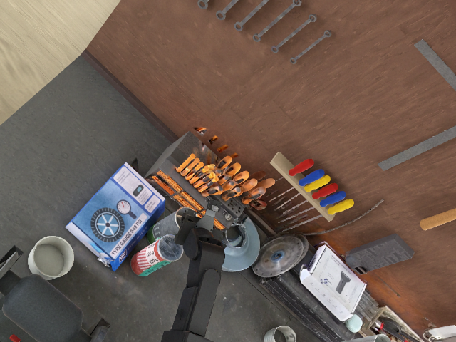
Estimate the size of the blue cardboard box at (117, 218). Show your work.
Physical span: about 24.8 cm
Endpoints: (89, 249), (149, 183)
Span in pixels = sqrt((149 - 89)^2 + (249 - 183)^2) = 89 px
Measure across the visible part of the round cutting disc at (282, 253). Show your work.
Physical span: about 16.7 cm
Endpoints: (252, 269), (302, 244)
Span in pixels = sqrt((302 - 252)^2 + (269 - 244)^2) = 56 px
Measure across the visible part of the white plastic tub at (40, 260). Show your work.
Physical span: about 10.3 cm
Endpoints: (33, 248), (71, 267)
Span in pixels = sqrt((71 - 33)^2 + (267 - 248)^2) = 42 px
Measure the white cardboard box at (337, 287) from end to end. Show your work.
Physical span: about 18.7 cm
Endpoints: (310, 261), (356, 305)
Span in pixels = sqrt((356 - 310)^2 + (305 - 261)^2) = 64 px
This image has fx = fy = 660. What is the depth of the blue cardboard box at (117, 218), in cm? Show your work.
Depth = focal length * physical span / span in pixels = 660 * 24.8 / 89 = 183.9 cm
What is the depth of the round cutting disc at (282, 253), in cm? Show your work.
Depth = focal length * physical span / span in pixels = 660 * 16.7 / 56 = 196.8 cm
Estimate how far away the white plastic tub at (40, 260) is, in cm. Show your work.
Depth = focal length * physical span / span in pixels = 660 * 10.3 / 42 = 161.9 cm
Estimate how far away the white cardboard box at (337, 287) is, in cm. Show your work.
Depth = focal length * physical span / span in pixels = 660 * 18.7 / 64 = 192.8 cm
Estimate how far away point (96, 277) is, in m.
1.716
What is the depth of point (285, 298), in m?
1.943
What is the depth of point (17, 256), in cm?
145.0
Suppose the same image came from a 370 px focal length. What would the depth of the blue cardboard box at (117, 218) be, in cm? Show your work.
Depth = focal length * physical span / span in pixels = 370 * 24.8 / 89 = 103.1 cm
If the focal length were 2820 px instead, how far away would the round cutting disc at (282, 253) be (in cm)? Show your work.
Depth = focal length * physical span / span in pixels = 2820 * 16.7 / 56 = 841.0 cm
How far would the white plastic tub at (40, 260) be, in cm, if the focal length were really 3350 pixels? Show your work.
Depth = focal length * physical span / span in pixels = 3350 * 10.3 / 42 = 821.5 cm
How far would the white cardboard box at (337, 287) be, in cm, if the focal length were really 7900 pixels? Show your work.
Depth = focal length * physical span / span in pixels = 7900 * 18.7 / 64 = 2308.3 cm
